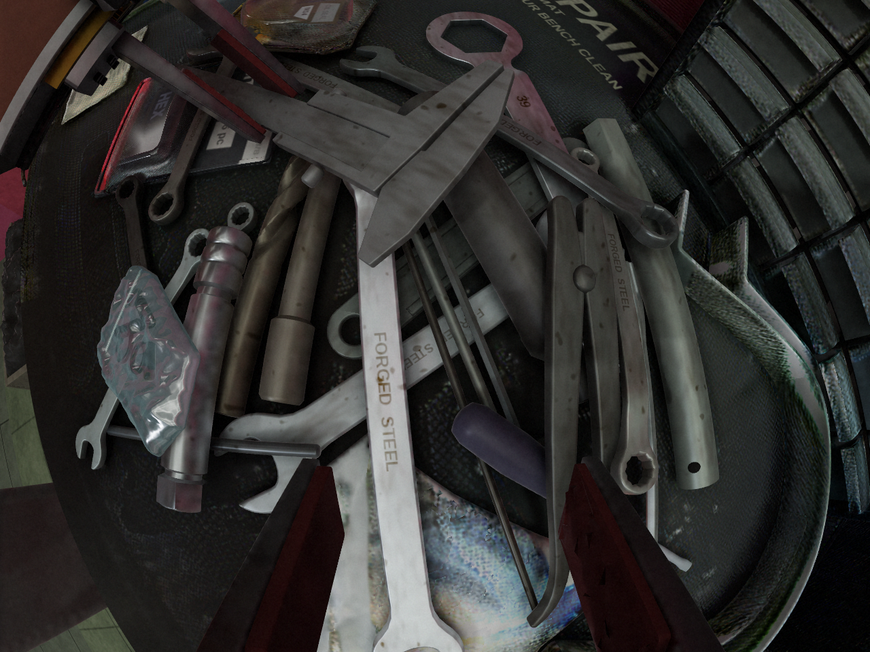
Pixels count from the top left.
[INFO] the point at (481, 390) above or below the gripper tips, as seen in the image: Above
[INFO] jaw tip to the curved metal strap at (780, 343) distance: 18 cm
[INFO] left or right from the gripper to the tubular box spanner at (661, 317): Right
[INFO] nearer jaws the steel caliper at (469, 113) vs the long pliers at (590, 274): The long pliers
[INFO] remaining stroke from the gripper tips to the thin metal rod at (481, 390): 7 cm
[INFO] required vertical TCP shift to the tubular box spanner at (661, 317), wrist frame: 2 cm up
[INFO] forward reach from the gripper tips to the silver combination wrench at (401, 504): 4 cm
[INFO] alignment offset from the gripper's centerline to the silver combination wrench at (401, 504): 2 cm to the left, then 4 cm down
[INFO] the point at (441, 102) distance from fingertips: 11 cm
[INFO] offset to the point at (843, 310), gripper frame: 20 cm to the right, then 3 cm up, then 5 cm forward
